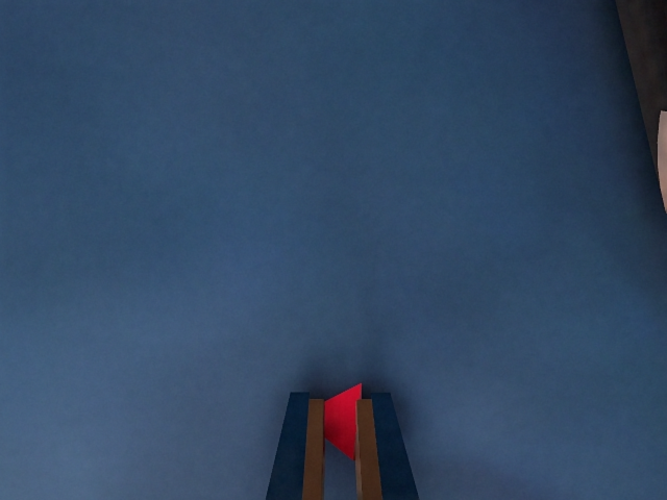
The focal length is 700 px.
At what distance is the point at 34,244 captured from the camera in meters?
0.135

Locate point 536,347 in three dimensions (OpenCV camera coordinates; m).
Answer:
(0.040, 0.019, 0.138)

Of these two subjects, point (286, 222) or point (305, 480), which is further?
point (286, 222)

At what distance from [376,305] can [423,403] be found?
23 mm

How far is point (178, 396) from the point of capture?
14.3 centimetres

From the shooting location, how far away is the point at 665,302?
0.442 ft

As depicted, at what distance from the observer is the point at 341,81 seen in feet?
0.414

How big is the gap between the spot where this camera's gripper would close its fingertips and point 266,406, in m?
0.016

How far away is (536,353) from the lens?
138mm

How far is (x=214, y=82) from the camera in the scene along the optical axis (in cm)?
12.6

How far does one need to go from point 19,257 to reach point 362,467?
0.077 meters

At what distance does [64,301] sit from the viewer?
13.8cm

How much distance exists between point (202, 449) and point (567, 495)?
7.7 cm

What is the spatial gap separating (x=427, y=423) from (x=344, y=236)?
0.043 metres

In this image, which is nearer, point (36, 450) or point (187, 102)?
point (187, 102)

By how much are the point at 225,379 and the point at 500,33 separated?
8.4cm

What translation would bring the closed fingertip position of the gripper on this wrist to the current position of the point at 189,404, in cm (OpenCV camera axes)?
(-3.1, -0.4, 0.4)

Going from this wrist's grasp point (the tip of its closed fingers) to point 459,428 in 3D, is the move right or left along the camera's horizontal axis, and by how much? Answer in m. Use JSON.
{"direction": "right", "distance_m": 0.024}

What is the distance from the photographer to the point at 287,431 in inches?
4.87

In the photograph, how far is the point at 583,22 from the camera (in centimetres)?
12.3

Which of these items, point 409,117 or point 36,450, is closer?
point 409,117

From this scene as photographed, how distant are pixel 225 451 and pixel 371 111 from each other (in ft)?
0.249

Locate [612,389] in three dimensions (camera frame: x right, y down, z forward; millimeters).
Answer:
(56, 28, 140)

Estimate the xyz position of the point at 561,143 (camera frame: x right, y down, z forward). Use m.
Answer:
(0.042, -0.020, 0.128)
